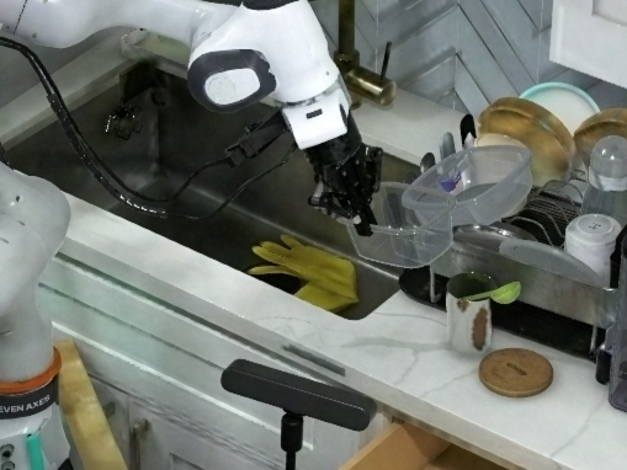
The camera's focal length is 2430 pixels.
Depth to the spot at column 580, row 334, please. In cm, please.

About 331 cm from the camera.

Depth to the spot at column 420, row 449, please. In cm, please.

About 338 cm from the camera.

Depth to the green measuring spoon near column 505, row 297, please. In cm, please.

About 319 cm from the camera.

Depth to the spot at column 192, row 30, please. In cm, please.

About 309 cm from the camera.

